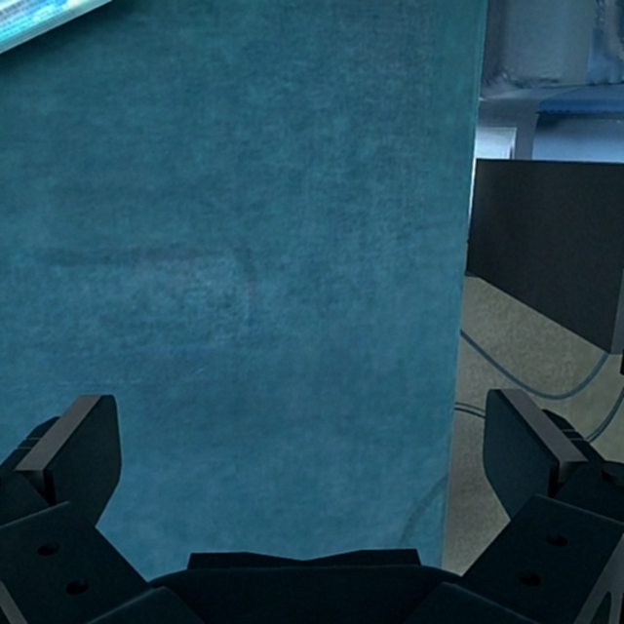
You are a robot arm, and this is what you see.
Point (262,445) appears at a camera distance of 47 centimeters.
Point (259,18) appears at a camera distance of 39 centimeters.
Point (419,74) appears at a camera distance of 41 centimeters.
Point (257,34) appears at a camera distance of 39 centimeters.
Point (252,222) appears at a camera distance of 42 centimeters.
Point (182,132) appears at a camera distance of 41 centimeters.
